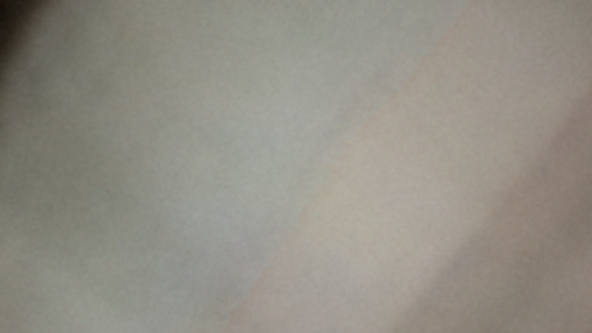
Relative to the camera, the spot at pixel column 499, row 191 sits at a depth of 14.4 centimetres.
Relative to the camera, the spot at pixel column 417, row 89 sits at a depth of 14.1 centimetres.
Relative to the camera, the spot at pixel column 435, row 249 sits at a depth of 14.0 centimetres.
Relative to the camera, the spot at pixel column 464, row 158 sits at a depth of 14.2 centimetres.
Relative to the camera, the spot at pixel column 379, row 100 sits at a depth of 13.9 centimetres.
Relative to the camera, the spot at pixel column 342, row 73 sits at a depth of 13.8 centimetres.
